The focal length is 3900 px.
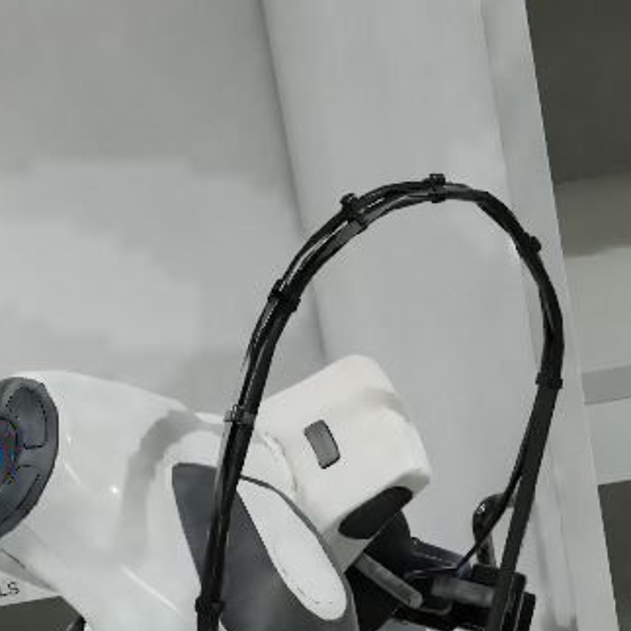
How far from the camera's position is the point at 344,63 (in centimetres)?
186.2

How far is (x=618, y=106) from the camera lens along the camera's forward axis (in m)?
2.353

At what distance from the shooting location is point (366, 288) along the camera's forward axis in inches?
76.45

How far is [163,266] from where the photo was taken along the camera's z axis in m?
2.051

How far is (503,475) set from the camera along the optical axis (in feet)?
5.826

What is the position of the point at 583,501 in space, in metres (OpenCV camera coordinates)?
(0.117, 0.081, 1.699)

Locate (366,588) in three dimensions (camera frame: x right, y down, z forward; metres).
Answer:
(0.021, 0.114, 1.619)

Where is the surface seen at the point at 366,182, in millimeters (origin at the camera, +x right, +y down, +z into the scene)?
(24, -64, 1883)

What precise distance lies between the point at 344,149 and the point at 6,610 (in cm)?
66.8

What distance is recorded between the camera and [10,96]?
201.2cm

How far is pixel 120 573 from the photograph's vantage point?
4.795 ft

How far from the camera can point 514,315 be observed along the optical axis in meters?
1.683

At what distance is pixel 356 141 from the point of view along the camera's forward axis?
188.1 cm
